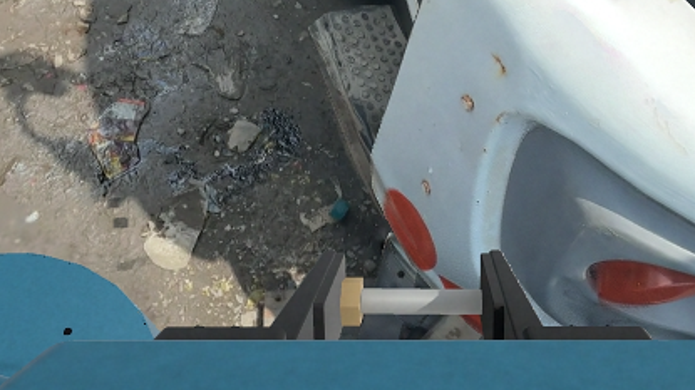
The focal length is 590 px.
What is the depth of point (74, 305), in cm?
100.5
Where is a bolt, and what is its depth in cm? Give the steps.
Pixel: (451, 300)
Edge pixels: (340, 302), (481, 302)
Size in the image = 481 - 340 = 141 px
True size ≈ 4.5 cm
Depth = focal length · true size / size in the image = 590 · 4.5 / 141 = 18.8 cm
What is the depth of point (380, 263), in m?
1.377
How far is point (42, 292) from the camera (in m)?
1.004
